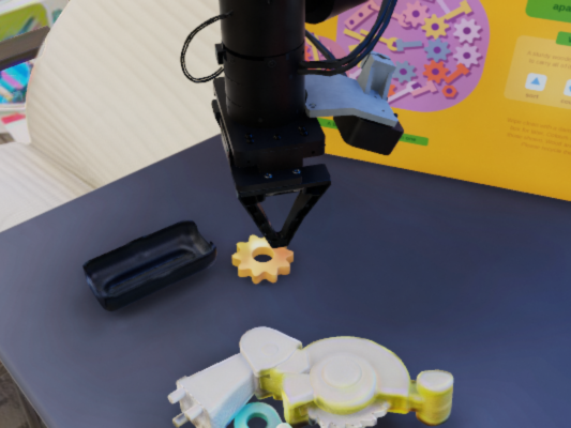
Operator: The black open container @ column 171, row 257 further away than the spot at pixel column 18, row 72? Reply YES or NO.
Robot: NO
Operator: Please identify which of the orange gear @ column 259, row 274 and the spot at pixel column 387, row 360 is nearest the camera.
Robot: The spot at pixel column 387, row 360 is closer.
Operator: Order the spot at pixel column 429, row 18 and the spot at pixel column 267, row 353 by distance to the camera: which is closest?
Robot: It looks like the spot at pixel column 267, row 353 is nearer.
